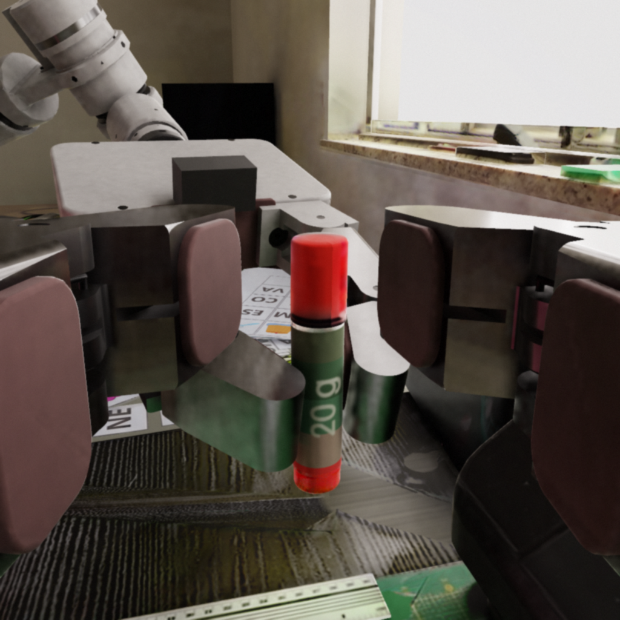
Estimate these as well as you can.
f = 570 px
the black rectangular slab at (512, 157) vs the green rectangular block at (606, 172) nearer camera = green rectangular block
closer one (the red glue cap at (314, 275), point (5, 556)) = point (5, 556)
point (186, 172)/point (101, 237) farther from lens = point (186, 172)
camera-to-point (435, 247) distance (millimetres) = 110
point (84, 340) camera range (millimetres) = 96
measured distance the black rectangular slab at (512, 157) to point (101, 237) (millimetres) = 544
